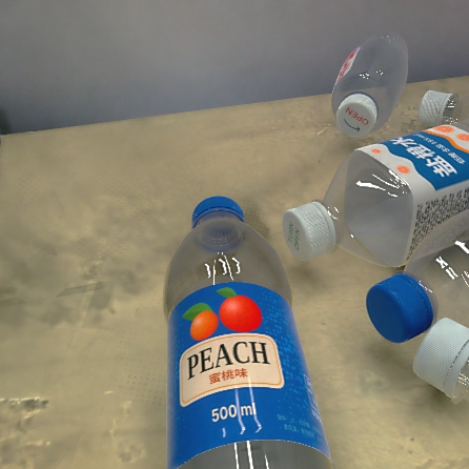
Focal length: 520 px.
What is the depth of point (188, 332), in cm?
20.6
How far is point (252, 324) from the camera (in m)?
0.203
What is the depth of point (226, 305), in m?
0.210
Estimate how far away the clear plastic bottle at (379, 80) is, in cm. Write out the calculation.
True span ≈ 5.8 cm
Edge pixels: (343, 64), (402, 91)
Span in pixels = sqrt((402 - 343)^2 + (91 - 64)^2) = 65 px
Distance from the camera = focal length * true span / span in pixels = 520 * 5.8 / 65 = 46.4 cm
